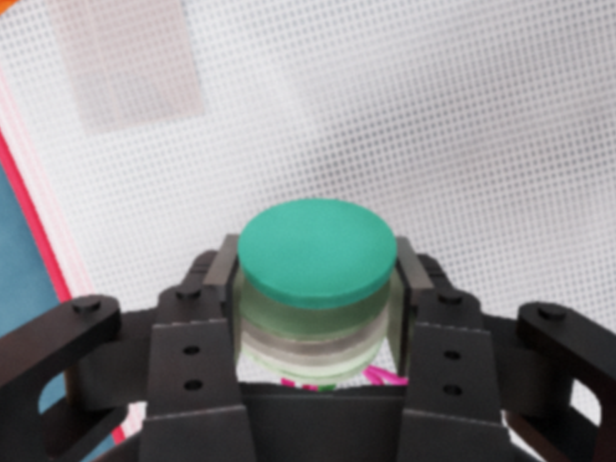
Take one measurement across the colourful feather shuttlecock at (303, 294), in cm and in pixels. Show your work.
Real size ≈ 3.6 cm
Edge pixels: (241, 299), (389, 289)
Size in the image = √((389 - 241)² + (299 - 289)²) = 148 px
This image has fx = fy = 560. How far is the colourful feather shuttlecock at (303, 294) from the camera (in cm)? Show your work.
Depth = focal length × real size / size in the image = 560 × 3.6 / 148 = 13.6 cm
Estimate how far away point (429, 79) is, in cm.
20.7
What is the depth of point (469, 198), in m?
0.219
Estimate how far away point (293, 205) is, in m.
0.145
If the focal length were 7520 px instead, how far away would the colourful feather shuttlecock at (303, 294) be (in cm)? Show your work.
Depth = focal length × real size / size in the image = 7520 × 3.6 / 148 = 182.9 cm
